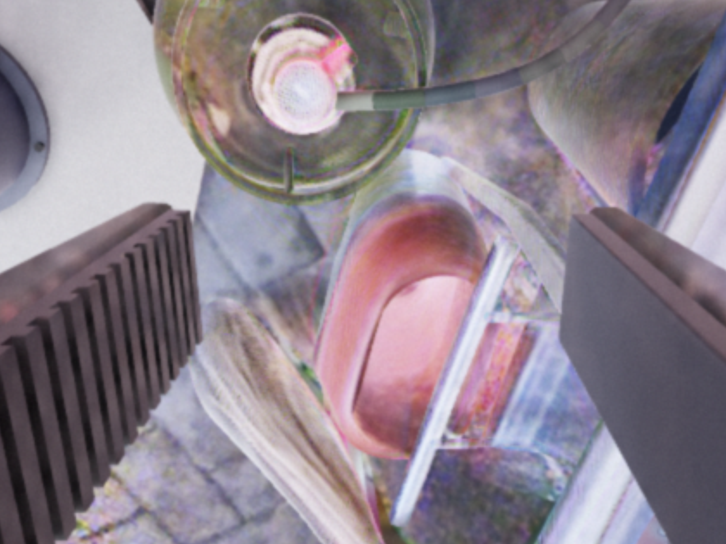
Depth reading at the stick broom at x=337, y=508?
A: 0.389 m B: 0.646 m

B: 0.646 m

Depth reading at the point at x=626, y=420?
A: 0.162 m B: 0.075 m

B: 0.075 m

Depth reading at the point at x=47, y=57?
A: 0.785 m B: 1.270 m

A: 0.785 m

Depth reading at the gas hose at x=484, y=88?
A: 2.090 m B: 0.523 m C: 1.046 m

B: 0.523 m

Depth reading at the green gas cylinder at x=242, y=87?
A: 0.439 m B: 1.259 m C: 0.624 m D: 0.886 m

C: 0.624 m

Depth reading at the point at x=343, y=263?
A: 0.348 m B: 0.652 m

B: 0.652 m

Checking: how far is the point at x=92, y=323 from the gas hose at x=484, y=88?
A: 0.048 m B: 0.104 m C: 0.486 m D: 0.225 m

C: 0.486 m

Let me check the distance from the point at x=343, y=263 to the green gas cylinder at x=242, y=87.
A: 0.062 m B: 0.087 m C: 0.173 m D: 0.123 m

C: 0.173 m

